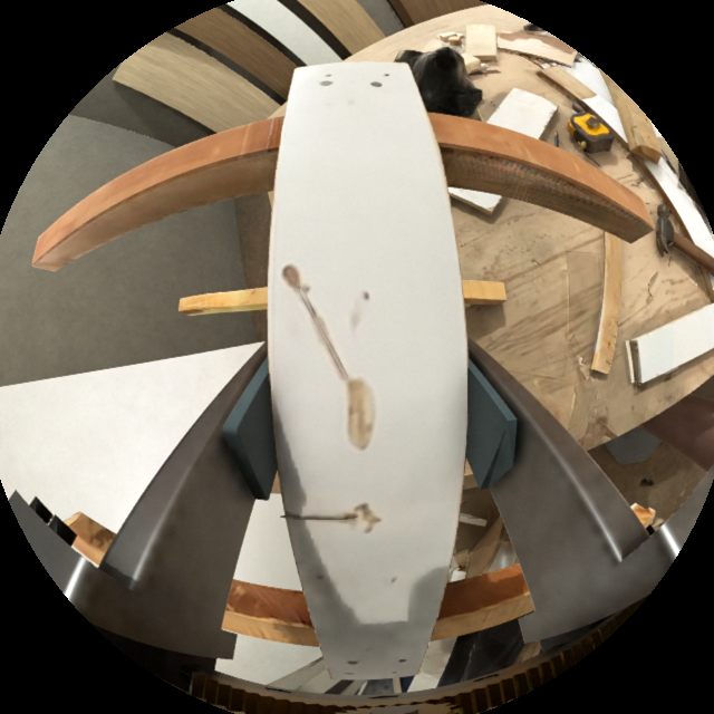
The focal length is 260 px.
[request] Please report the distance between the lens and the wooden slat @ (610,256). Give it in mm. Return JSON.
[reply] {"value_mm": 222}
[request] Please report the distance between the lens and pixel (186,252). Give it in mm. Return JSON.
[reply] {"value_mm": 1358}
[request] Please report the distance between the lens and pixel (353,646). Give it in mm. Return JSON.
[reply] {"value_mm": 58}
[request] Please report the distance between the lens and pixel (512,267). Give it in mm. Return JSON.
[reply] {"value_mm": 314}
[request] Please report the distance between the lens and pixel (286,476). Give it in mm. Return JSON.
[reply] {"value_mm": 57}
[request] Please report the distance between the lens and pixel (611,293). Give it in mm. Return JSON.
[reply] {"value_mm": 227}
